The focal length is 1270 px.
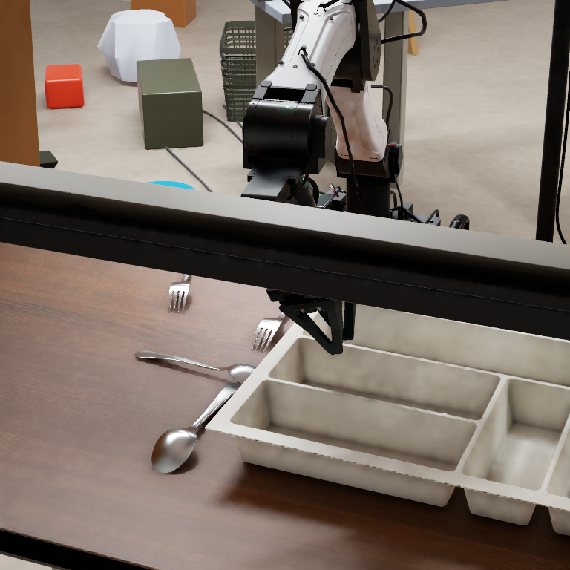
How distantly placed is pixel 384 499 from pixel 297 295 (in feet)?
0.738

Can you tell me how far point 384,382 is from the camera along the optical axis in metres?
1.426

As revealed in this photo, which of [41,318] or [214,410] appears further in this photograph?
[41,318]

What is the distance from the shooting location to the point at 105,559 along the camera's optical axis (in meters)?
1.181

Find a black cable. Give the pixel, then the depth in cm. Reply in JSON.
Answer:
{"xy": [568, 96], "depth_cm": 163.8}

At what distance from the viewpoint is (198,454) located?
1331mm

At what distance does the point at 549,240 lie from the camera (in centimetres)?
171.1

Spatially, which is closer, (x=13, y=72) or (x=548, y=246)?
(x=548, y=246)

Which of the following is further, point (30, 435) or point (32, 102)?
point (32, 102)

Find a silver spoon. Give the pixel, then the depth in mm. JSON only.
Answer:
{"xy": [174, 448], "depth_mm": 1312}

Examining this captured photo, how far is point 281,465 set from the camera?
1296mm

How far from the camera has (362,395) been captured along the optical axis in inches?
56.37

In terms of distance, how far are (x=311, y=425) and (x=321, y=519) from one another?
0.152 m

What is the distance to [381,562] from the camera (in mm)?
1169

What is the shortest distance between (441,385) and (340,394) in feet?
0.428

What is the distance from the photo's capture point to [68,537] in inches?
47.51

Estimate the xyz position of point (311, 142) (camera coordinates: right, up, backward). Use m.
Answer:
(0.026, 0.143, -1.269)

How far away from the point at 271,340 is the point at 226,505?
0.325 m

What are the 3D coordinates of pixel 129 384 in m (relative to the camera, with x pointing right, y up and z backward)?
(-0.179, -0.115, -1.460)

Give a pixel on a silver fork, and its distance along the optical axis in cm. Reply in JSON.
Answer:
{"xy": [268, 324], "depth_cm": 155.4}
